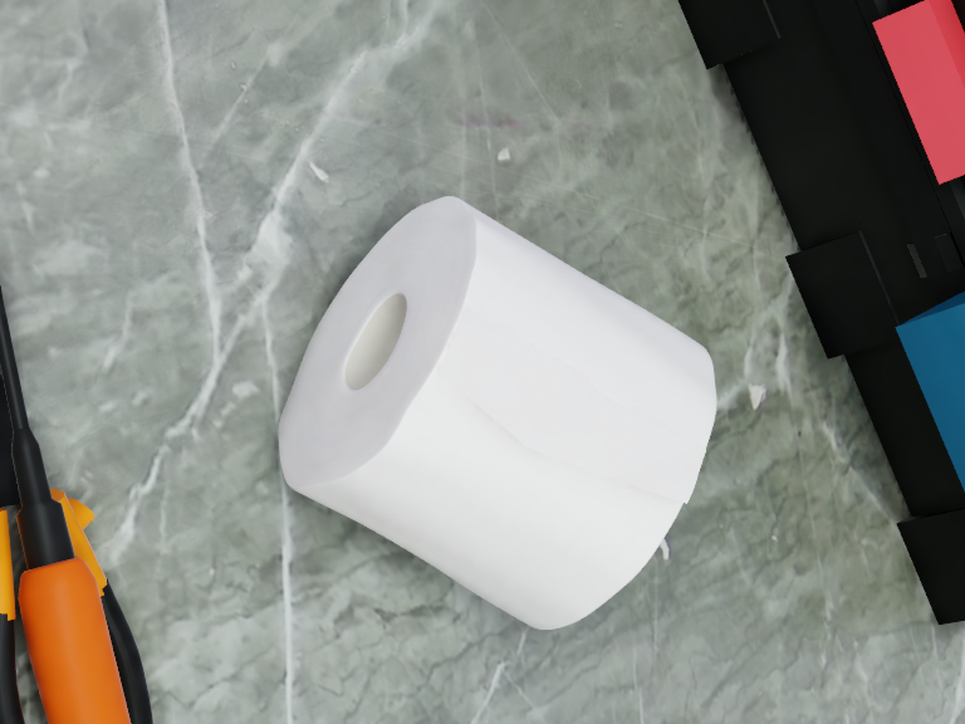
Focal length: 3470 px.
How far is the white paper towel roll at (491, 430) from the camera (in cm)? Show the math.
True size ≈ 10.7 cm
Edge pixels: (417, 556), (585, 275)
Apparent size = √((585 - 417)² + (556 - 275)²) = 327 px
Depth = focal length × true size / apparent size = 3470 × 10.7 / 327 = 113.5 cm
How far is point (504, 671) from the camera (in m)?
1.204
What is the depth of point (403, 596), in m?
1.187
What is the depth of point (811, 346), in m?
1.306
